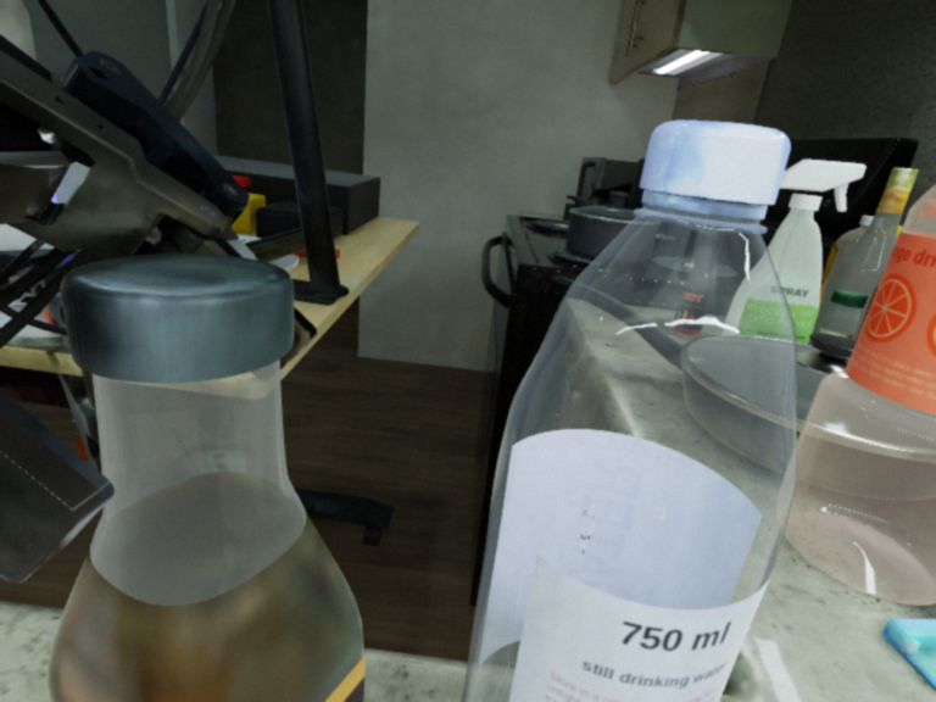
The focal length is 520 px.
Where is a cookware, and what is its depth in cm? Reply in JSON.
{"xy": [623, 213], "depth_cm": 104.7}
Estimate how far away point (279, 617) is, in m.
0.12
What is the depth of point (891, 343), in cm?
31.7
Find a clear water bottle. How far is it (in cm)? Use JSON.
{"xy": [622, 514], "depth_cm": 11.9}
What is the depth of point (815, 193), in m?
1.04
